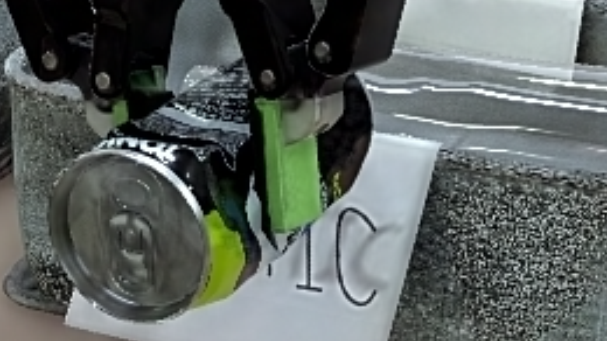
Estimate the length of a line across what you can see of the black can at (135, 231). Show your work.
Actual size ≈ 6.1 cm
Edges: (63, 272), (251, 167)
Apparent size = √((251 - 63)² + (272 - 167)²) = 215 px
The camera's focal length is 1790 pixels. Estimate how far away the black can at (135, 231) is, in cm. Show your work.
Distance from the camera = focal length × actual size / apparent size = 1790 × 6.1 / 215 = 50.8 cm
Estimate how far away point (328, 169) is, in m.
0.54
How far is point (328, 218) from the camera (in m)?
0.67
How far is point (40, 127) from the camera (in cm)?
72.6
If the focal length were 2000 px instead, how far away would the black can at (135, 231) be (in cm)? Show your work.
Distance from the camera = focal length × actual size / apparent size = 2000 × 6.1 / 215 = 56.7 cm
